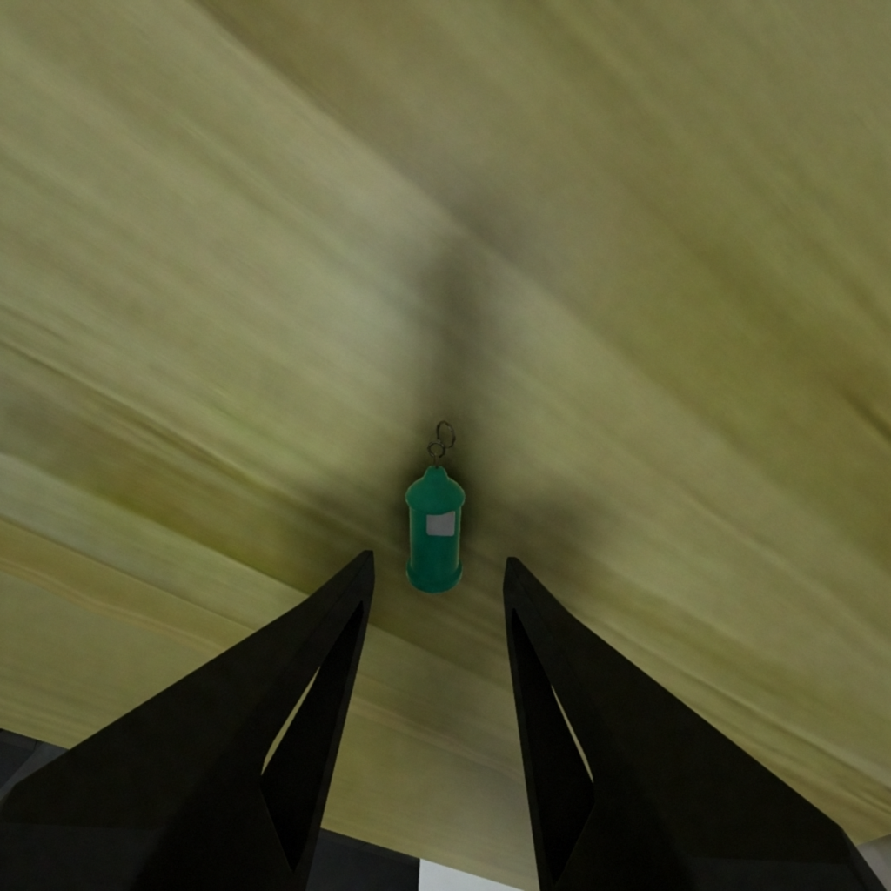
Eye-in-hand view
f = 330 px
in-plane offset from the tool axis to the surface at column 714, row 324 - right: 0.074 m, up: 0.074 m
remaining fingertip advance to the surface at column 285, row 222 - 0.015 m
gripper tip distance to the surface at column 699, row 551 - 0.095 m
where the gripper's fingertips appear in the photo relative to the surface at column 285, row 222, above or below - below
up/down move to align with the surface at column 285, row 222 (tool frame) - up: 0.097 m
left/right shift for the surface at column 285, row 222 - left: 0.038 m
